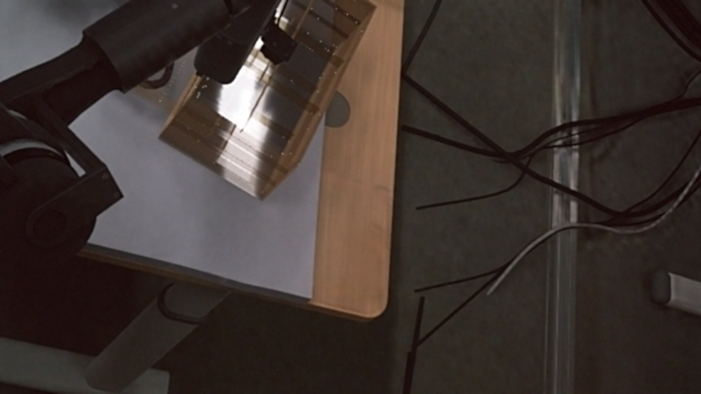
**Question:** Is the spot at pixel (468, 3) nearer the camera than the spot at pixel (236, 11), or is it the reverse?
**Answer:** spot at pixel (236, 11)

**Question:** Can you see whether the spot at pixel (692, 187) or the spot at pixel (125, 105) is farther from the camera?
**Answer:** spot at pixel (692, 187)

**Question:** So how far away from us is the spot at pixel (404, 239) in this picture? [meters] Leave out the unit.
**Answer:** 2.27

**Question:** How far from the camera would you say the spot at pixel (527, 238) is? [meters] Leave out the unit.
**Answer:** 2.39

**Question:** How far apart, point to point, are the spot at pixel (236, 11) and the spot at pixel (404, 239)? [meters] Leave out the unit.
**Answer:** 1.21

